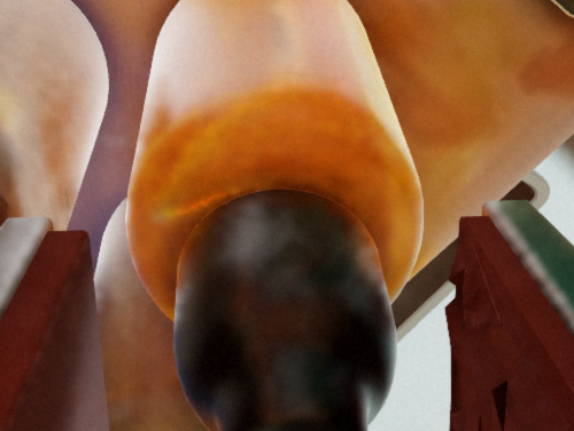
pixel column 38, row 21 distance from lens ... 11 centimeters
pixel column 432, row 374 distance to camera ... 110 centimeters
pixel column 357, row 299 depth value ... 7 centimeters
